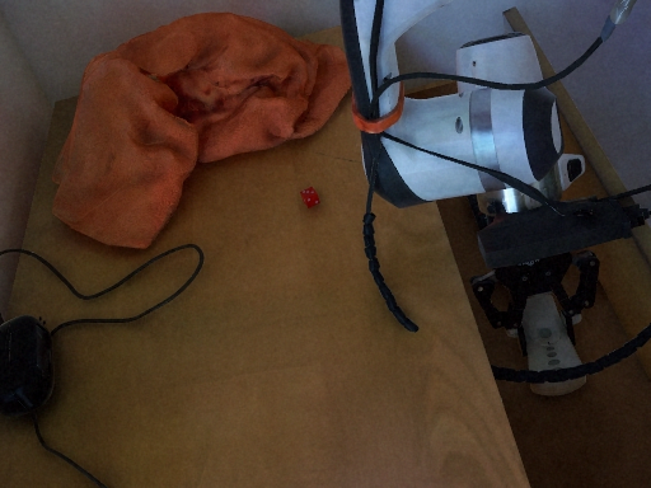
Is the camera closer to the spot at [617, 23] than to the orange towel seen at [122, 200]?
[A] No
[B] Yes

[B] Yes

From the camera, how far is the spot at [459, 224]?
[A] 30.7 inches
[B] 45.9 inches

[B] 45.9 inches

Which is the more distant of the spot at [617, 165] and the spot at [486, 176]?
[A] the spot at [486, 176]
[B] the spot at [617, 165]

[B] the spot at [617, 165]

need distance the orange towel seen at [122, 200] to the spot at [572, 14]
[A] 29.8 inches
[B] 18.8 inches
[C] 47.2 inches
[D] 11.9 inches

[A] 29.8 inches

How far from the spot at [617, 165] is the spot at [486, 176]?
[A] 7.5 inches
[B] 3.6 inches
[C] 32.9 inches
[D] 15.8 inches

[C] 32.9 inches

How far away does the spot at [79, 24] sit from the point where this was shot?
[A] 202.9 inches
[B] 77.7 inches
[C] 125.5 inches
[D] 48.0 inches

[D] 48.0 inches

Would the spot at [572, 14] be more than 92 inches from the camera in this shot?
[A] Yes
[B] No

[B] No

